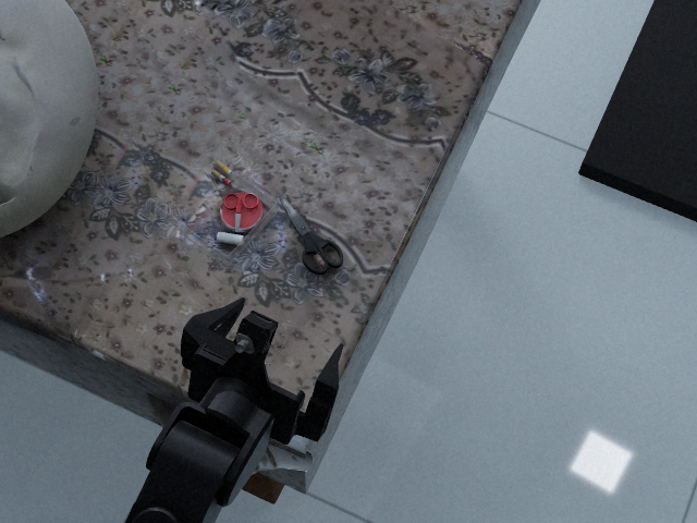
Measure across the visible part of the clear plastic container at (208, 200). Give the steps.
Real size ≈ 10.9 cm
Edge pixels: (178, 179), (255, 235)
Apparent size = sqrt((255 - 178)^2 + (235 - 179)^2) = 95 px
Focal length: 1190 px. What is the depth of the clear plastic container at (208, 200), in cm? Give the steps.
Depth = focal length * real size / apparent size = 1190 * 10.9 / 95 = 136.5 cm
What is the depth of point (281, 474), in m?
1.311
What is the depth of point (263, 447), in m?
1.015
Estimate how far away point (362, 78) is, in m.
1.397
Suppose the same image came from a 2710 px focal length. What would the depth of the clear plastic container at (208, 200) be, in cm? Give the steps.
Depth = focal length * real size / apparent size = 2710 * 10.9 / 95 = 310.9 cm
